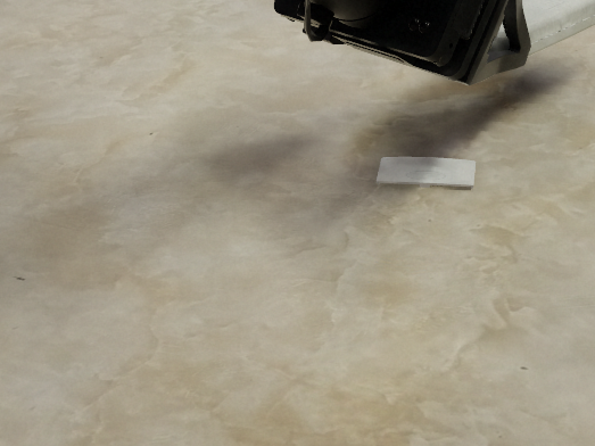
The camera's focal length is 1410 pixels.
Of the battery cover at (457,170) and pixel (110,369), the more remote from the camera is the battery cover at (457,170).
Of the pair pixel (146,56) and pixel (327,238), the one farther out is pixel (146,56).
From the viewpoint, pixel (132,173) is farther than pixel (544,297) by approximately 11.8 centimetres.
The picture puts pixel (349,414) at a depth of 53.4 centimetres.
